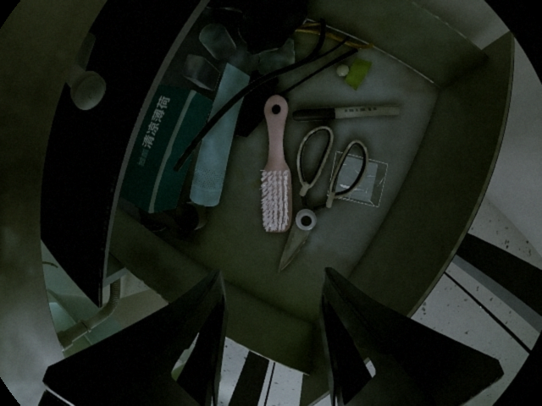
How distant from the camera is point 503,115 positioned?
8.5 cm

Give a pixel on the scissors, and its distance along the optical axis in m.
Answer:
(295, 233), 0.253 m

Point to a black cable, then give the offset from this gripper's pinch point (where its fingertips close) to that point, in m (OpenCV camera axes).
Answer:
(233, 102), offset (-0.038, -0.136, 0.109)

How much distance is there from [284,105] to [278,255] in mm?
181

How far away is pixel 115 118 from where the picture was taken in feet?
0.414

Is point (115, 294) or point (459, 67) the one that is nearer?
point (459, 67)

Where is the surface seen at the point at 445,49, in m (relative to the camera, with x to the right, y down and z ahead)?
(0.178, -0.158, 0.138)

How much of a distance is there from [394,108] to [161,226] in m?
0.321

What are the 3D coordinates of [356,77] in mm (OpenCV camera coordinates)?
(102, -151, 223)

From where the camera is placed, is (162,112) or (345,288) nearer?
(345,288)

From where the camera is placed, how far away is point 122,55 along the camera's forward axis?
0.387ft

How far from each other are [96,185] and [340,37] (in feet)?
1.026

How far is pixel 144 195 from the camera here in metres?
0.235

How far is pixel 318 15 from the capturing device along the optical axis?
0.666 feet

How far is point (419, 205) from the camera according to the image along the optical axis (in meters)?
0.176

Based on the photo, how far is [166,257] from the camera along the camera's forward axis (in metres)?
0.269

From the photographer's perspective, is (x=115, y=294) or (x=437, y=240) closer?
(x=437, y=240)

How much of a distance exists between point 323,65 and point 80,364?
1.000 feet

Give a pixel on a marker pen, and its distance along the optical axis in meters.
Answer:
(370, 109), 0.218 meters

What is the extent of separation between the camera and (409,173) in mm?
226
